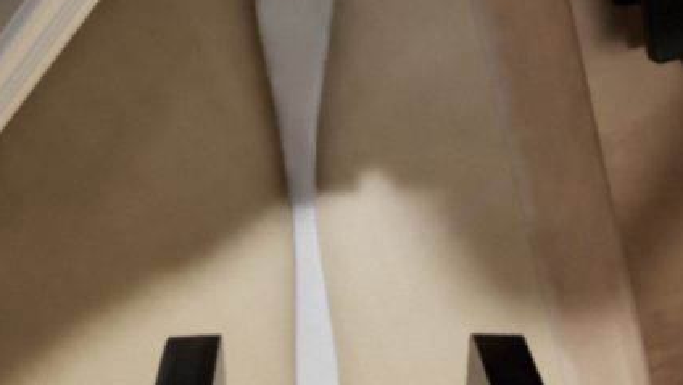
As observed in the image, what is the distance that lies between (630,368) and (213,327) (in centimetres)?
11.3

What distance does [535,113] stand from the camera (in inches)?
8.74

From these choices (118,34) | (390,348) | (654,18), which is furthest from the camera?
(654,18)

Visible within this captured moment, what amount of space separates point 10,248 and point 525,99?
132mm

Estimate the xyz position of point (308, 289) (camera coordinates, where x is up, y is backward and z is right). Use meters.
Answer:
(-0.024, -0.228, -0.008)

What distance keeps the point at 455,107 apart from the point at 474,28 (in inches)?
0.75

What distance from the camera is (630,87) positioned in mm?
1001

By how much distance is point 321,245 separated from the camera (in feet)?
0.750

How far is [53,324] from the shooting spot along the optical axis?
0.762 ft

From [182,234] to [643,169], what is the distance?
887 millimetres

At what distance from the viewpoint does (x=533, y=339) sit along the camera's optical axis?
0.239 m

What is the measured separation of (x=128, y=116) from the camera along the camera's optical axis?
0.217 metres

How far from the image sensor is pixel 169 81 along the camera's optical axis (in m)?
0.215

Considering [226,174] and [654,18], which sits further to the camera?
[654,18]

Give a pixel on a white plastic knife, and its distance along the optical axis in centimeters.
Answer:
(290, 58), 21.1 centimeters

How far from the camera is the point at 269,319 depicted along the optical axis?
234 mm

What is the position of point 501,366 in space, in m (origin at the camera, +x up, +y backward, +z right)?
(-0.022, -0.114, 0.020)

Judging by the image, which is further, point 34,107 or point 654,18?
point 654,18
